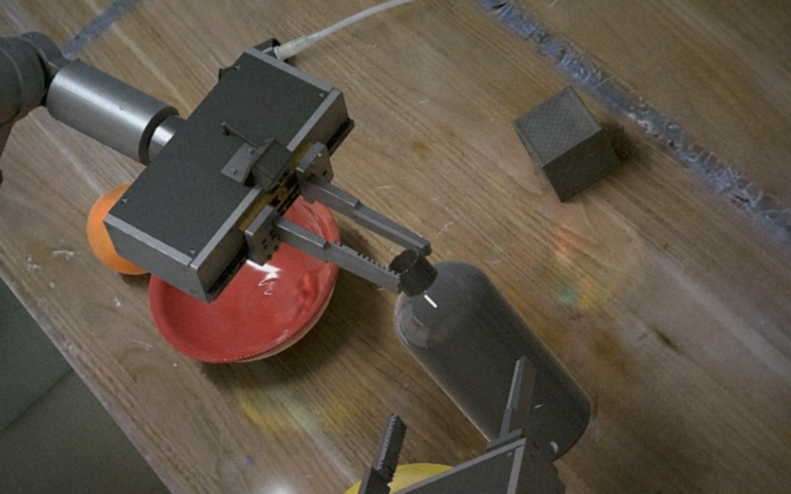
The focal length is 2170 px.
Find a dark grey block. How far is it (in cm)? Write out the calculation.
Pixel: (566, 136)
Edges: (540, 102), (592, 184)
Apparent size = sqrt((592 - 540)**2 + (184 - 102)**2) = 97 px
True size ~ 7.5 cm
Depth = focal length * true size / apparent size = 2170 * 7.5 / 97 = 167.8 cm
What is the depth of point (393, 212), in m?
1.75
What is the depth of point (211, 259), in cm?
136.6
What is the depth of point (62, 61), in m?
1.47
